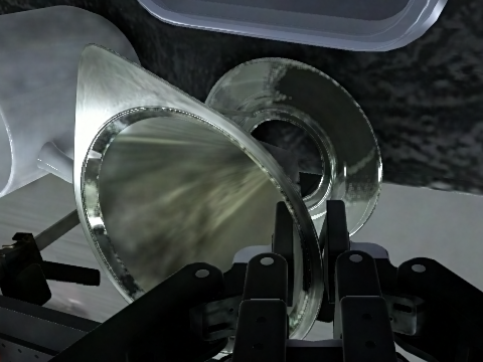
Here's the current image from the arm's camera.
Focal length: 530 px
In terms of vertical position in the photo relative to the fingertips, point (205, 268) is further down.
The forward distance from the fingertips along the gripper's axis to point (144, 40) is 0.108 meters.
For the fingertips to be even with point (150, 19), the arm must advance 0.106 meters.
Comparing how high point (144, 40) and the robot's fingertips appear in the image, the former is higher.
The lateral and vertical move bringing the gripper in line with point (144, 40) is 0.087 meters to the left and 0.046 meters up.
